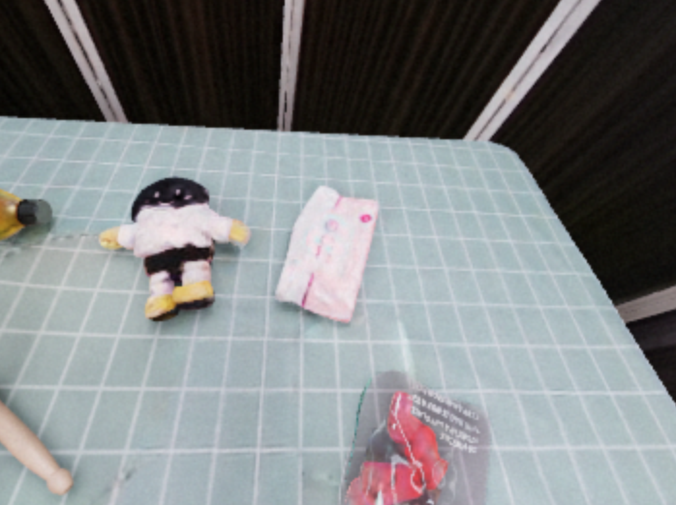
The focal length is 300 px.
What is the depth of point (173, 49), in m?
0.784
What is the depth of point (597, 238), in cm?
74.0
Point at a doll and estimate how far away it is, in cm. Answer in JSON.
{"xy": [183, 221], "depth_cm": 35.7}
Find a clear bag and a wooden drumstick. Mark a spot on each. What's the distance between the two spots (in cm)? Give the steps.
Clear bag: pixel (444, 444), depth ≈ 27.3 cm
Wooden drumstick: pixel (22, 445), depth ≈ 25.1 cm
Gap across the image ≈ 36.1 cm
Depth gap = 27.3 − 25.1 = 2.2 cm
Distance = √(gap across the image² + depth gap²) = √(36.1² + 2.2²) = 36.2 cm
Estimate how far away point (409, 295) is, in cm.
37.9
